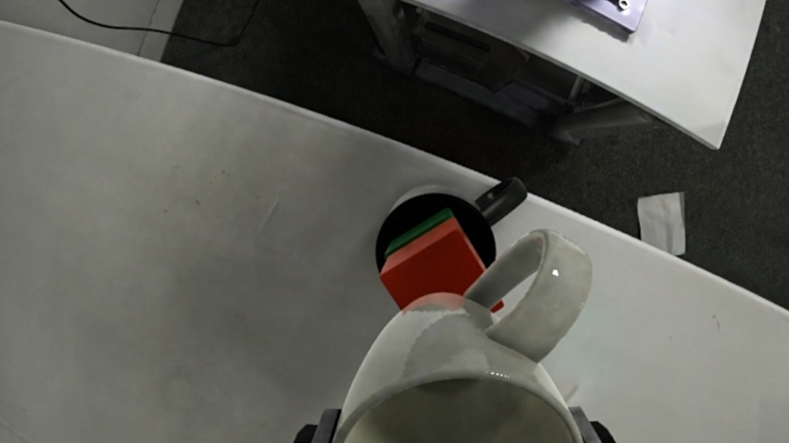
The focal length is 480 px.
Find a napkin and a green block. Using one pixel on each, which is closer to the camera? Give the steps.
Napkin: pixel (655, 221), depth ≈ 131.3 cm
Green block: pixel (440, 217), depth ≈ 30.7 cm
Compare the depths: 30.7 < 131.3
Answer: green block
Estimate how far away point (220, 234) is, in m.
0.43
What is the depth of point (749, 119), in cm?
125.5
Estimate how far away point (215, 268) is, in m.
0.44
